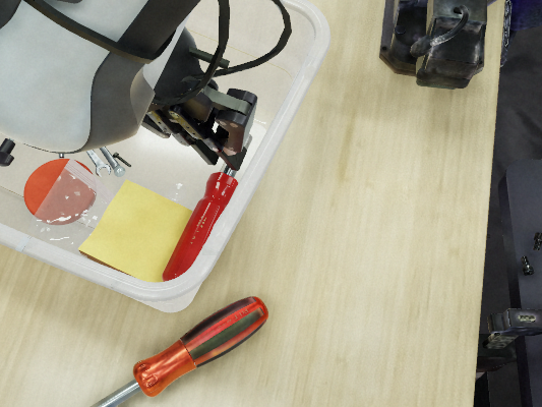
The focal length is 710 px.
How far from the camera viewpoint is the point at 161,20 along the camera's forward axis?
8.87 inches

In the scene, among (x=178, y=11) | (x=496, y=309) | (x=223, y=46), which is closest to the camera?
(x=178, y=11)

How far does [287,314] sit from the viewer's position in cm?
58.1

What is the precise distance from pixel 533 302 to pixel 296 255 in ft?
0.68

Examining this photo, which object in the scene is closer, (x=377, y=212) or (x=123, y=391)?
(x=123, y=391)

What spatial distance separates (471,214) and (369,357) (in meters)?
0.16

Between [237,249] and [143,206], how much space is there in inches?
3.49

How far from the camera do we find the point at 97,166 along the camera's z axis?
63.3 centimetres

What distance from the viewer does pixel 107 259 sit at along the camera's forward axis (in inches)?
22.96

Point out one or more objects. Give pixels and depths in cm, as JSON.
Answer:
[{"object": "flat red lid", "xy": [55, 167], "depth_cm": 62.3}, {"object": "red screwdriver", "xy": [151, 380], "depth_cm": 52.7}]

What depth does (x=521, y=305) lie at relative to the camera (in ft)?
2.00

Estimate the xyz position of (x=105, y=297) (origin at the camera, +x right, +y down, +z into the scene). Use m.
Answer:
(-0.137, 0.078, 0.584)

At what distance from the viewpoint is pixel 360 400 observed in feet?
1.81

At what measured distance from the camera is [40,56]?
25.6 cm

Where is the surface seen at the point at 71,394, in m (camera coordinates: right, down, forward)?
(-0.155, 0.148, 0.548)

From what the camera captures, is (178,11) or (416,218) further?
(416,218)

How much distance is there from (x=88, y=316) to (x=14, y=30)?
36.6 cm

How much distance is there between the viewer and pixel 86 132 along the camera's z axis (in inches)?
11.69
